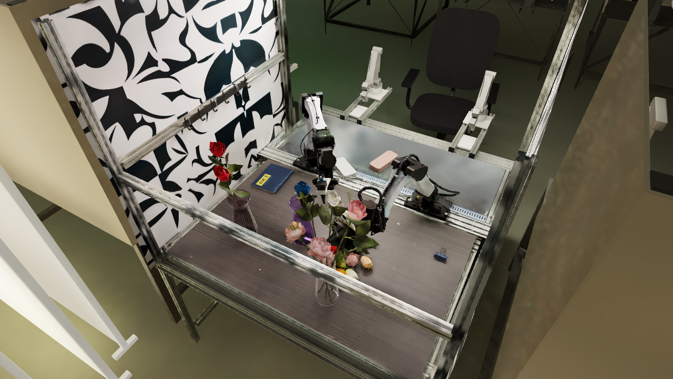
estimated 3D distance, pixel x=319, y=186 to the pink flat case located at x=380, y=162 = 0.62 m.
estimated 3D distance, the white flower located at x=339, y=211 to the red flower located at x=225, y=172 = 0.41 m.
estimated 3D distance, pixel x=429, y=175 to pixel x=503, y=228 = 1.34 m.
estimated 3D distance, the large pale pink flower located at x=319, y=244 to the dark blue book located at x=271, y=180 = 0.82 m.
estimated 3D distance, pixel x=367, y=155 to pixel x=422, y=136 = 0.38 m.
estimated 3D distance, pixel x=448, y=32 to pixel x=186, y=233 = 2.29 m.
